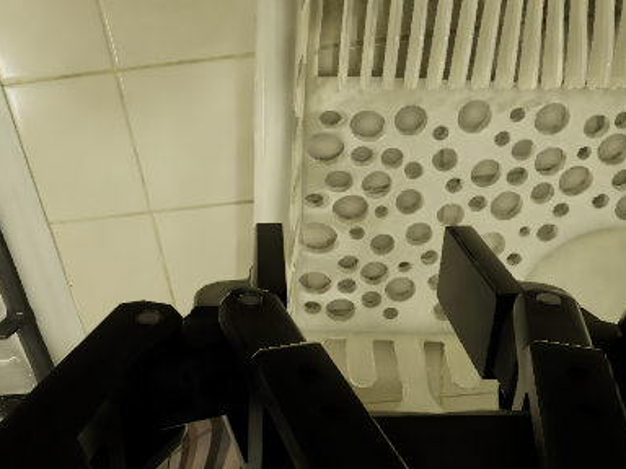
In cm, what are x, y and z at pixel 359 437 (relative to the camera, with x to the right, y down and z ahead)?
(0.6, 2.6, 8.5)

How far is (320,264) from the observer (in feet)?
1.692

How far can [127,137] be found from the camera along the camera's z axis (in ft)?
1.554

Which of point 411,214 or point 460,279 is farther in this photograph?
point 411,214

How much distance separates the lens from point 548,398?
9.5 centimetres

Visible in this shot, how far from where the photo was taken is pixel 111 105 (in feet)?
1.512

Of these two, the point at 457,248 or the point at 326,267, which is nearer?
the point at 457,248

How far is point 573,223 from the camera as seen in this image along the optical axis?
1.677 feet

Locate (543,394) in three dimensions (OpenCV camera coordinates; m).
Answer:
(0.033, 0.023, 0.096)

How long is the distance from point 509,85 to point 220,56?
18.9 centimetres

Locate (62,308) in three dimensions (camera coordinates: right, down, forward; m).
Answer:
(-0.214, 0.064, 0.561)

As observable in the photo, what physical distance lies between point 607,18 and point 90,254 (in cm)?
40.1

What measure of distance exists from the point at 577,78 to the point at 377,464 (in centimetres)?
40.3

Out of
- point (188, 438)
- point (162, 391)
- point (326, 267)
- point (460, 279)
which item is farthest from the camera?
point (188, 438)

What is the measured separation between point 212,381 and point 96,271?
43.8cm

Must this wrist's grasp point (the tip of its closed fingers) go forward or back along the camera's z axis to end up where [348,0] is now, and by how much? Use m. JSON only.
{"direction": "forward", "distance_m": 0.226}

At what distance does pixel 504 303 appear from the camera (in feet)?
0.449

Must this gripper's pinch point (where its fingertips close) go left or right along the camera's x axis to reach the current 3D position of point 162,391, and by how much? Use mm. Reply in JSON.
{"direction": "left", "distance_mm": 39}

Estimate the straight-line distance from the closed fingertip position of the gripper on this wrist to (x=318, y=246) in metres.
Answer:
0.353

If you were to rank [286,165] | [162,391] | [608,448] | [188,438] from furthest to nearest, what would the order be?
1. [188,438]
2. [286,165]
3. [162,391]
4. [608,448]

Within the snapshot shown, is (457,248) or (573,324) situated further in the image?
(457,248)

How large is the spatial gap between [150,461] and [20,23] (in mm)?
396

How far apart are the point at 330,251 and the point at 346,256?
0.087 ft

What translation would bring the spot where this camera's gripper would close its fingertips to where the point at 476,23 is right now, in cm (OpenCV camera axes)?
(9.6, -14.5, 27.1)

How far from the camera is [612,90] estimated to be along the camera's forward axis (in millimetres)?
458

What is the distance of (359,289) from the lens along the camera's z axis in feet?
1.745

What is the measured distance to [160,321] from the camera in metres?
0.116
